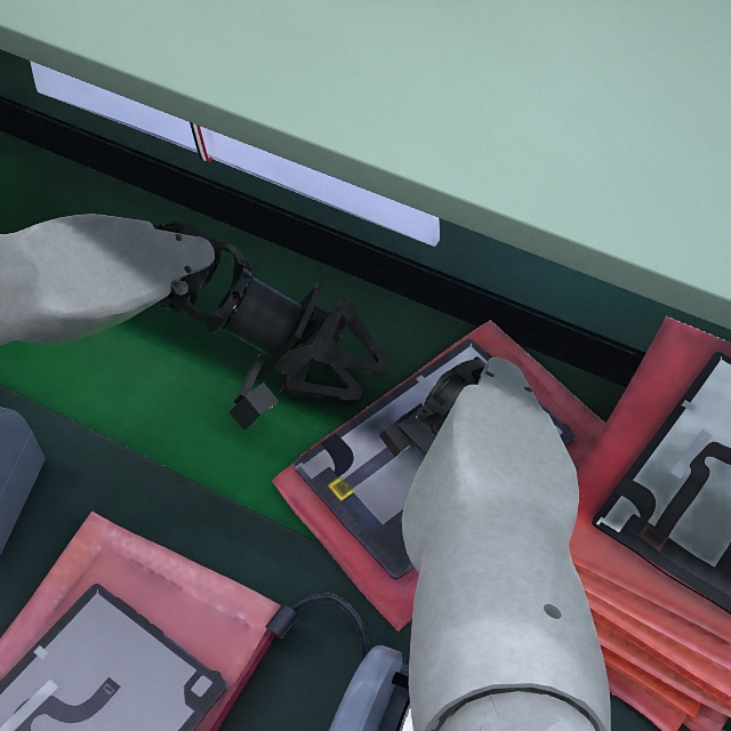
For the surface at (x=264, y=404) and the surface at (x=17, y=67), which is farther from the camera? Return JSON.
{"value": "surface at (x=17, y=67)"}
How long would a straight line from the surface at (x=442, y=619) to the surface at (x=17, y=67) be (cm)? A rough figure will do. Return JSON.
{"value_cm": 108}
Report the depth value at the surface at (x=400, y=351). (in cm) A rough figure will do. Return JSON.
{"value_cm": 115}
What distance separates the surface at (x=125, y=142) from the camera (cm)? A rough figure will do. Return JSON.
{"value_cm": 133}
